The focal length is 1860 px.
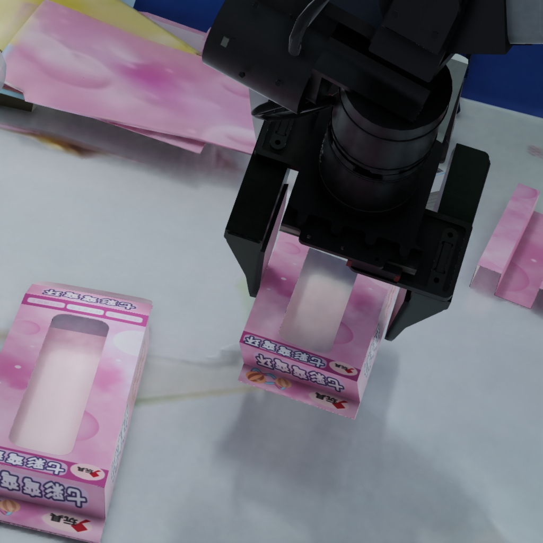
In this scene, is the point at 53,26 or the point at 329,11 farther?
the point at 53,26

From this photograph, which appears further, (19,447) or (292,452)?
(292,452)

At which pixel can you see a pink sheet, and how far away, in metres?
(189, 106), 1.400 metres

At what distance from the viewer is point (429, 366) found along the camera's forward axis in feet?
3.977

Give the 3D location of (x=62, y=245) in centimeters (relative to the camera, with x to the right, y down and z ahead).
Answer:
(-13.8, -1.7, 122.5)

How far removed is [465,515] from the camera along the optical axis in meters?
1.071

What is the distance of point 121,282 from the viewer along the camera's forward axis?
120.1 cm

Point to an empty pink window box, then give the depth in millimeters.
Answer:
(71, 455), 981 millimeters

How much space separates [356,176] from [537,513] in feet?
0.797

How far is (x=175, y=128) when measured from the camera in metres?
1.359

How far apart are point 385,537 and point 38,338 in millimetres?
230

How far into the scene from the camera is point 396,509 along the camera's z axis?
3.467 feet

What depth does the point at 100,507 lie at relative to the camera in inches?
38.13

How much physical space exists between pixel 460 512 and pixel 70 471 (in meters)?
0.240

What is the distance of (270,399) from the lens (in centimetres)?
112.5

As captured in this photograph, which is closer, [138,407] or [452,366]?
[138,407]

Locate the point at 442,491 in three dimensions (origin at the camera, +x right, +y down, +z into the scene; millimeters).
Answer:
(100, 129, 1086)

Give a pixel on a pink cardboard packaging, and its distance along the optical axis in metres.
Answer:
(504,247), 1.357 metres

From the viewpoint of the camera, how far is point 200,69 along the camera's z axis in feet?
4.804

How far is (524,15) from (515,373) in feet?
1.268
